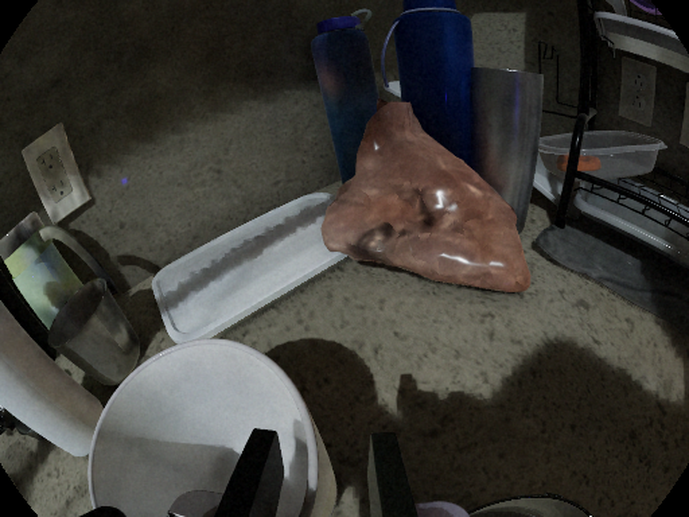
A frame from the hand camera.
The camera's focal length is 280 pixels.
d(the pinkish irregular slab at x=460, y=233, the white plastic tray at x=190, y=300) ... 0.274 m.
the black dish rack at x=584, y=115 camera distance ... 0.217 m.
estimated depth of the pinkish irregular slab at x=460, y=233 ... 0.229 m.
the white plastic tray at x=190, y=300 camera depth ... 0.256 m.
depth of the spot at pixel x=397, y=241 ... 0.245 m.
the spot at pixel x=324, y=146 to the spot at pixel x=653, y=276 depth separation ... 0.270 m.
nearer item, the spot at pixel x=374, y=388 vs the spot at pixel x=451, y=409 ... The spot at pixel x=451, y=409.
